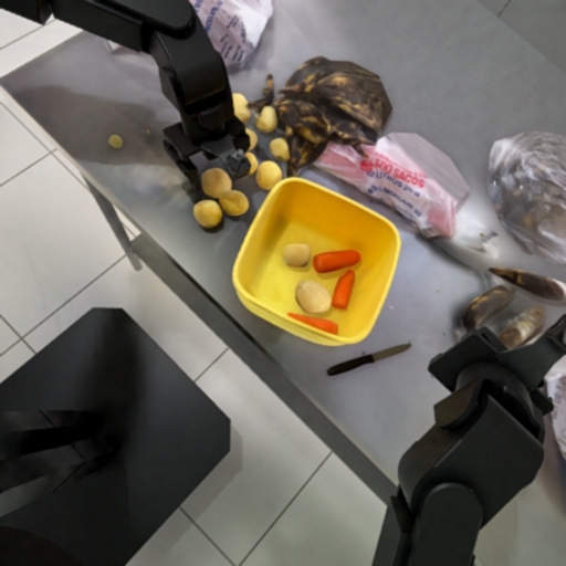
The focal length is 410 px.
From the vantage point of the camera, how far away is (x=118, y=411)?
1.205 meters

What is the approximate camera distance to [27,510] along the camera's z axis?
110.0 centimetres

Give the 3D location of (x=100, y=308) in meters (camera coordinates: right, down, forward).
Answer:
(-0.566, 0.080, 1.282)

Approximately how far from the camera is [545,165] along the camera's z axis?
740mm

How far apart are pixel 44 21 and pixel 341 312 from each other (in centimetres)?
53.5

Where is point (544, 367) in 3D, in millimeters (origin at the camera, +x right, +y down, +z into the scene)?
(239, 77, 379)

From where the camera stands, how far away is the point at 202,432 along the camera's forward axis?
1224 millimetres

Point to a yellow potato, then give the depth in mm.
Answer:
[216,182], 652 mm

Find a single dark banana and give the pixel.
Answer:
(535, 285)

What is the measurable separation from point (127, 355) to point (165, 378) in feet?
0.440

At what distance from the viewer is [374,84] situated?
78.7 cm

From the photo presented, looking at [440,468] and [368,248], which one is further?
[368,248]

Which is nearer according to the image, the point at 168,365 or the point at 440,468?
the point at 440,468

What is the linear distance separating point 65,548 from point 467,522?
1177 millimetres

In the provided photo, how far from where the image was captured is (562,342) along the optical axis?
0.354 metres

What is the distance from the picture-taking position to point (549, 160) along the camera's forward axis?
74.7 cm

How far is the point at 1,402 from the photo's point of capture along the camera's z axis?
1.164 metres

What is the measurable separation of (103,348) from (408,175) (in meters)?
1.009
